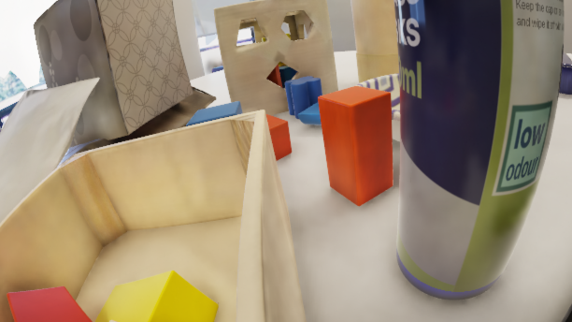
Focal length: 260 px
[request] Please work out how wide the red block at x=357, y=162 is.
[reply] That'd be about 0.039 metres.
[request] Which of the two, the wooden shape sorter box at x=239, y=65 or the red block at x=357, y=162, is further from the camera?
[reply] Farther: the wooden shape sorter box
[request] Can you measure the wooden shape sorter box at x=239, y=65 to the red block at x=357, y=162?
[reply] approx 0.215 metres
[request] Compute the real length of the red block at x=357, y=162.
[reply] Approximately 0.066 metres.
